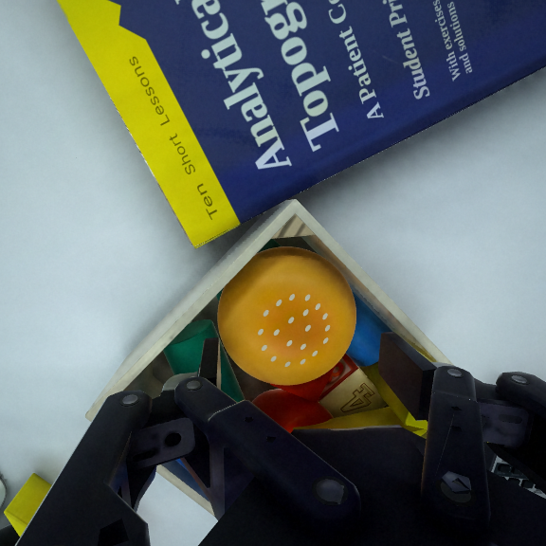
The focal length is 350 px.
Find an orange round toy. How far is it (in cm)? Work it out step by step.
Pixel: (285, 304)
Edge pixels: (238, 366), (336, 268)
Apparent size = sqrt((336 - 238)**2 + (366 - 268)**2) = 139 px
Real size ~ 6.8 cm
Distance = focal length * real size / apparent size = 350 * 6.8 / 139 = 17.1 cm
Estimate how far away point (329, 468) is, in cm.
7.2
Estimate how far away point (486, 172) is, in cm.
21.1
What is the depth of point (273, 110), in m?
0.153
